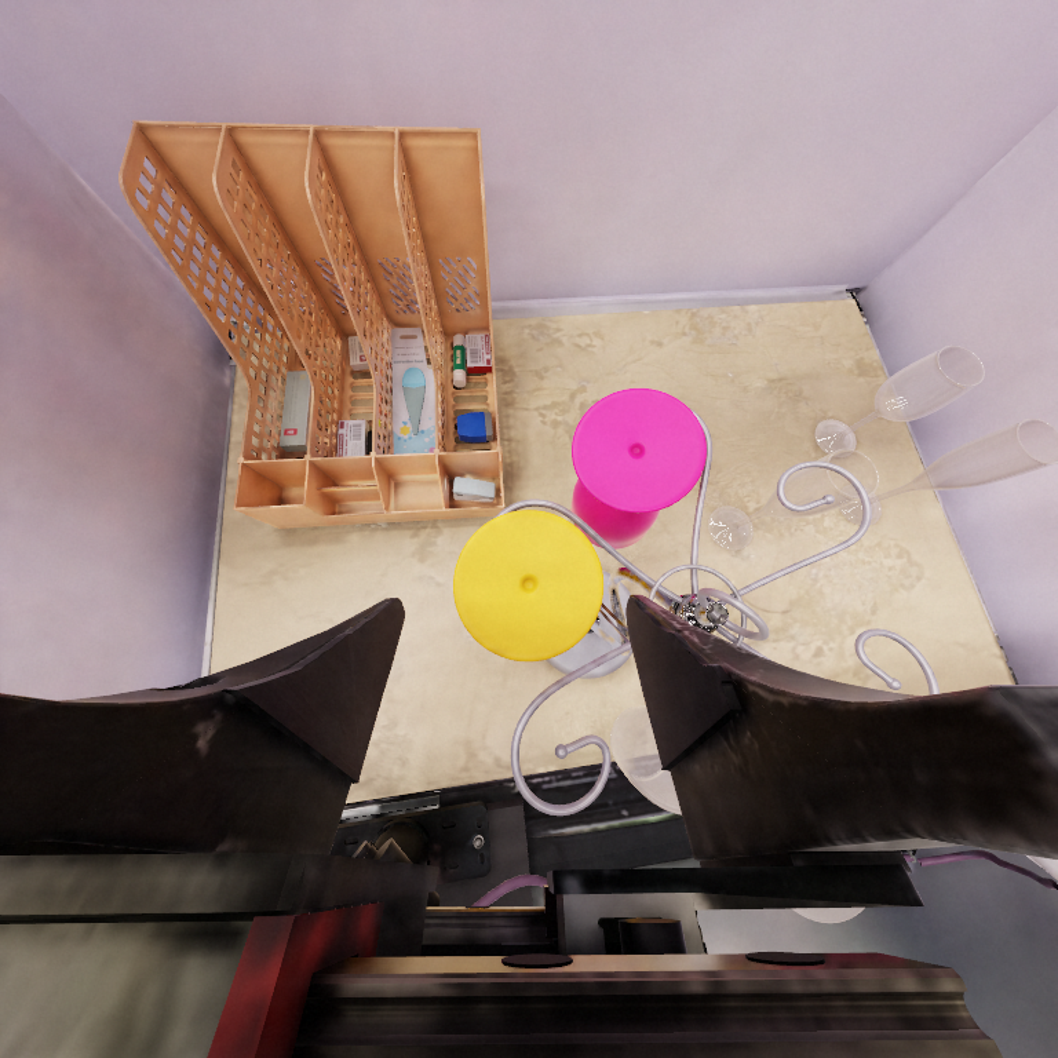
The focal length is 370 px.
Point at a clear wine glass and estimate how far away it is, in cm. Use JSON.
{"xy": [956, 469], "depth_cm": 43.8}
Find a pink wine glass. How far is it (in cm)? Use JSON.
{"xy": [642, 478], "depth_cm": 21.2}
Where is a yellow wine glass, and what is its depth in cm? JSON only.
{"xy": [510, 579], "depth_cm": 18.7}
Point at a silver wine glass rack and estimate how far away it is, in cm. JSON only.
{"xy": [591, 656], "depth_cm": 48.8}
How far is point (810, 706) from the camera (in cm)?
5.7
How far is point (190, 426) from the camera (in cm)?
52.2
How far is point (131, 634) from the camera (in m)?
0.427
